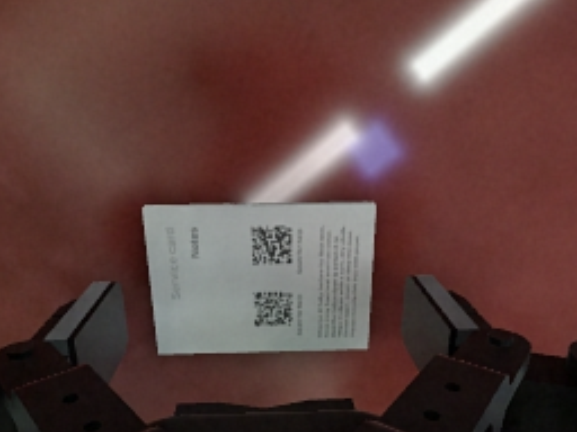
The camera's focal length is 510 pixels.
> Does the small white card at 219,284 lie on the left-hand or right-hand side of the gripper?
Left
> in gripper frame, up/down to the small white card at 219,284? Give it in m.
0.002 m up
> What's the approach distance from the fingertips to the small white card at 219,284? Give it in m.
0.010 m
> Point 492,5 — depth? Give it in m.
0.141 m
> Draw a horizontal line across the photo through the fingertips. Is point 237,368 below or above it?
Below
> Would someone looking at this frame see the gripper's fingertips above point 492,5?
No
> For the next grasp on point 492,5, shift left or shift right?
Right
